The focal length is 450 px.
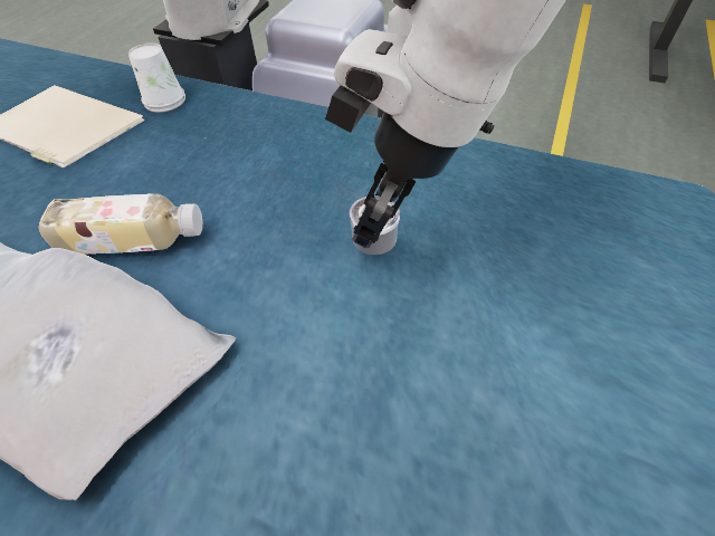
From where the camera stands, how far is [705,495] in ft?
1.277

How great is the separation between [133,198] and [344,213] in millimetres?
267

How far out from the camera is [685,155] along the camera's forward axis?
71.55 inches

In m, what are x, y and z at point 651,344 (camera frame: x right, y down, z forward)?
(0.316, 0.082, 0.479)

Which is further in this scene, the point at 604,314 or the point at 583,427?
the point at 604,314

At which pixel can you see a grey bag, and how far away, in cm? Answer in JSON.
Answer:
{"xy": [82, 376], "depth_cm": 42.5}

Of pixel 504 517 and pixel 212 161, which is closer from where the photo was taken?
pixel 504 517

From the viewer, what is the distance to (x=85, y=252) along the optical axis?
1.857 ft

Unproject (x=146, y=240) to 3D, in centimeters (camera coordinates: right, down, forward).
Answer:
(-26.1, -3.4, 55.3)

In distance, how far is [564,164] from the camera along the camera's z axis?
26.10 inches

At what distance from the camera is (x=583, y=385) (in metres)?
0.453

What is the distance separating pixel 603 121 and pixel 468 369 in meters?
1.948

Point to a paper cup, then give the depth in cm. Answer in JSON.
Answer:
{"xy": [144, 58], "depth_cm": 70.9}

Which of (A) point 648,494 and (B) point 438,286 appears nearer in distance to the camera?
(A) point 648,494

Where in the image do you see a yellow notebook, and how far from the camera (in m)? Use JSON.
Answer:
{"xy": [48, 132], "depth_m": 0.733}

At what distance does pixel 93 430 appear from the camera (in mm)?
406

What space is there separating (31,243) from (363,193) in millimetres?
449

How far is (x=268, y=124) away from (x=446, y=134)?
18.26 inches

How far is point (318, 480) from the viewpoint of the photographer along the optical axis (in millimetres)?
404

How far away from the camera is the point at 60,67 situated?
87.9 cm
